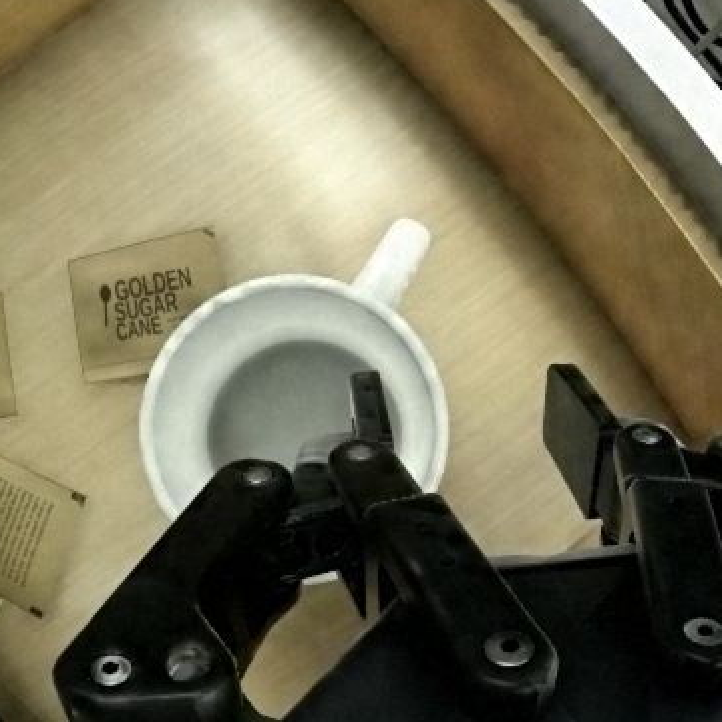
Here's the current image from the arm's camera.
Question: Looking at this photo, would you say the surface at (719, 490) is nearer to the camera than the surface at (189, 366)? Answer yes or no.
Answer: Yes

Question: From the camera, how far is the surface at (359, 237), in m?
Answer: 0.275 meters

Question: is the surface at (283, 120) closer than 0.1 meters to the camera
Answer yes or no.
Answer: No

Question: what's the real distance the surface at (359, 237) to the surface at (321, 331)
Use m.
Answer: 0.057 meters

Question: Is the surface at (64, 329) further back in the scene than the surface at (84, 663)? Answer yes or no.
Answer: Yes

